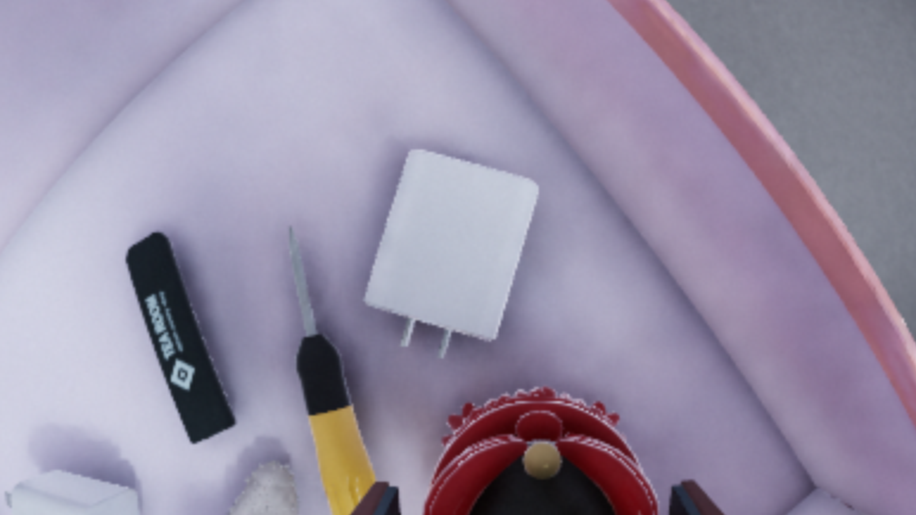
left or right to line up w/ the wide white charger seen at (449, 274)? Tell me briefly. Left, no doubt.
tool tip to the black rectangular bar, in tool frame
No need to be exact. Reply in plain English. 13 centimeters to the left, 6 centimeters up and 3 centimeters forward from the fingertips.
Which side of the fingers is the yellow handled screwdriver seen at (331, 423) on, and how far over? No need to be exact. Tell me briefly. 7 centimeters to the left, approximately.
Does the TCP fall short of pixel (914, 145) after 6 centimeters along its heading? (yes/no) yes
How far vertically does the yellow handled screwdriver seen at (331, 423) sit from the gripper's forward line, in the gripper's own frame? No need to be exact. Tell me briefly. About 2 centimeters up.
To center the gripper on pixel (914, 145), go left or right? Tell me briefly. Right, judging by the image.
